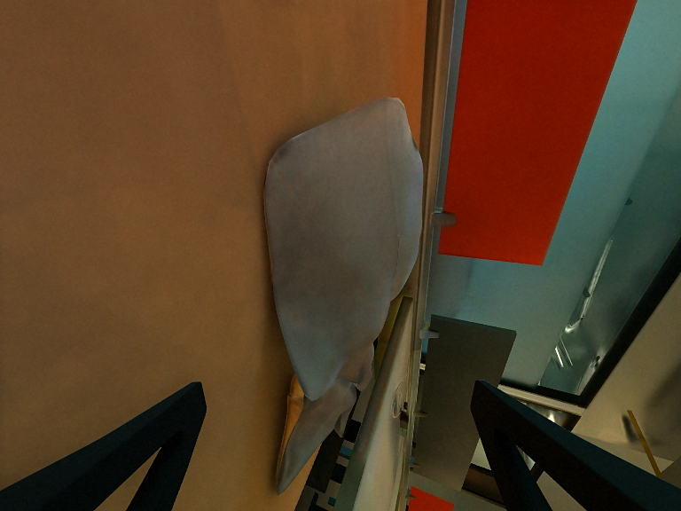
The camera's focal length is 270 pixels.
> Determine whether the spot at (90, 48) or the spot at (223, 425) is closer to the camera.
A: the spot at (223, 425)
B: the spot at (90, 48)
B
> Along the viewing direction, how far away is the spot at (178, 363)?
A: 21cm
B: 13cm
B
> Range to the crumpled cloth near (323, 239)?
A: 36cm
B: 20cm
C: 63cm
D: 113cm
B
